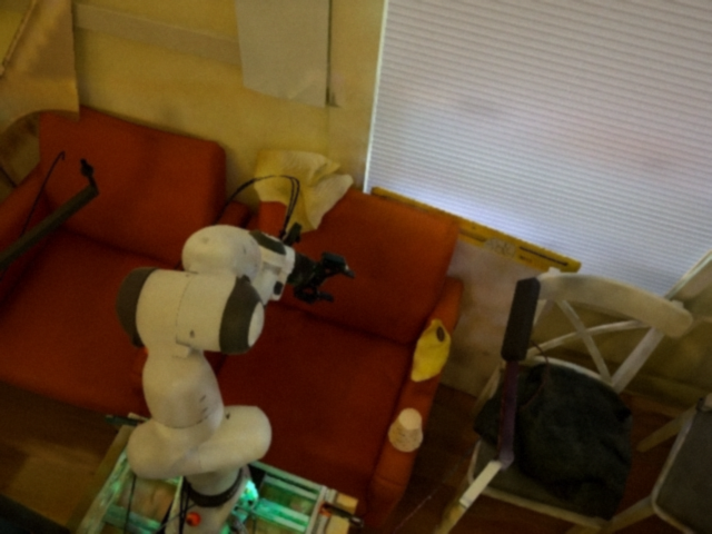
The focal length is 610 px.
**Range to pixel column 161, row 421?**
0.93 metres.

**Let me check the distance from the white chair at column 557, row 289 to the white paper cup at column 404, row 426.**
0.56 metres.

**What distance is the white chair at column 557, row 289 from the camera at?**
1.67 metres.

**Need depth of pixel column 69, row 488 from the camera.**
2.15 metres.

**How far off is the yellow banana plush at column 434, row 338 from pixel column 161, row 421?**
0.96 metres.

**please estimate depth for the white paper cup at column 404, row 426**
1.50 metres.

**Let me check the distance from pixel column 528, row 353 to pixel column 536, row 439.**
0.28 metres.

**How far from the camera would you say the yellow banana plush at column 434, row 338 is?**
1.74 metres.

